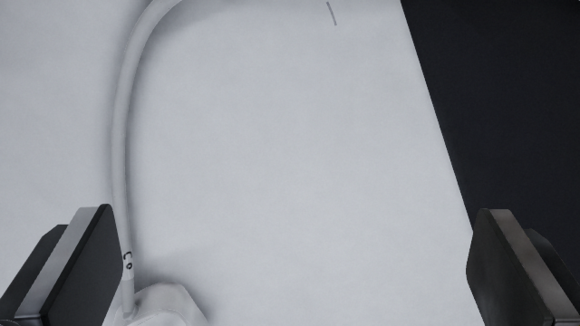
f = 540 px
Distance from the spot at pixel (113, 142) to the spot at pixel (311, 79)? Report lengths in cm. Tell me briefly.
Answer: Roughly 9.7 centimeters in a straight line.
Distance from the spot at pixel (427, 300) to the spot at pixel (143, 84)? Report lengths in cm. Tell me briefly.
Answer: Roughly 19.4 centimeters in a straight line.
Distance from the spot at pixel (175, 282) to the spot at pixel (407, 33)? Report lengths in cm. Tell me briefly.
Answer: Roughly 18.3 centimeters in a straight line.
Which is more close to camera, the spot at pixel (143, 84) or the spot at pixel (175, 282)? Answer in a sentence.
Answer: It's the spot at pixel (143, 84).
Please determine whether the spot at pixel (407, 33) is closer to the camera than the spot at pixel (427, 300). Reply YES or NO.
Answer: YES
